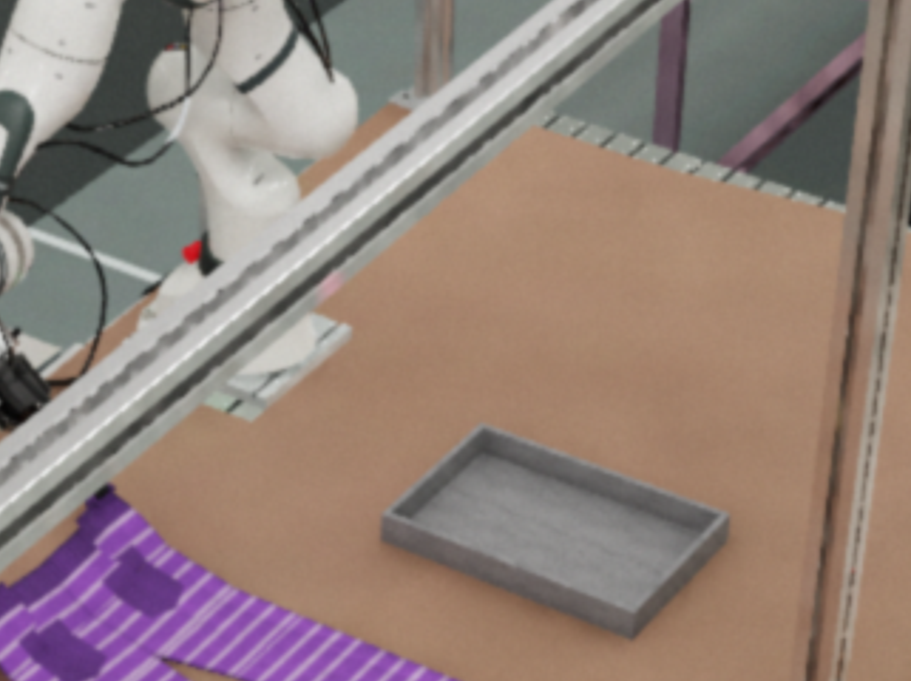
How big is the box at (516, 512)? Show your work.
Actual span: about 33.5 cm
Opposite edges: (423, 476), (689, 580)
Apparent span = sqrt((689 - 423)^2 + (580 - 476)^2) = 286 px
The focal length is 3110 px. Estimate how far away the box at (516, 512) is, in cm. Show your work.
Distance = focal length * actual span / apparent span = 3110 * 33.5 / 286 = 364.3 cm
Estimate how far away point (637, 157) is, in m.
4.140
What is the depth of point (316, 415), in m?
3.733
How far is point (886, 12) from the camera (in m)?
2.399
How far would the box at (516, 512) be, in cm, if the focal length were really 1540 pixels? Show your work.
Distance = focal length * actual span / apparent span = 1540 * 33.5 / 286 = 180.4 cm
